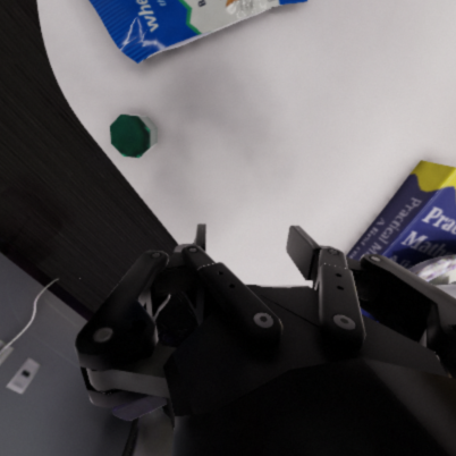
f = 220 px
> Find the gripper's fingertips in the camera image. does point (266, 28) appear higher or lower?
Point (266, 28) is higher in the camera image.
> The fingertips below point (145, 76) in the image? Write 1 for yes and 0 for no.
1.
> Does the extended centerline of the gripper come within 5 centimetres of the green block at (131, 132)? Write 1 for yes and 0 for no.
0
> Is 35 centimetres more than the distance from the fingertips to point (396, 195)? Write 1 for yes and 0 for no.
1
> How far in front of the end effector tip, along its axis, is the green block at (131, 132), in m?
I'd say 0.069 metres.
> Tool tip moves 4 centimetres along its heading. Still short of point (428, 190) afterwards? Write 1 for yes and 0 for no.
1
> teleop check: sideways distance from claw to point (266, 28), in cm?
2.6 centimetres to the right, approximately.
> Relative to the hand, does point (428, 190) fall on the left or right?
Right, I think.
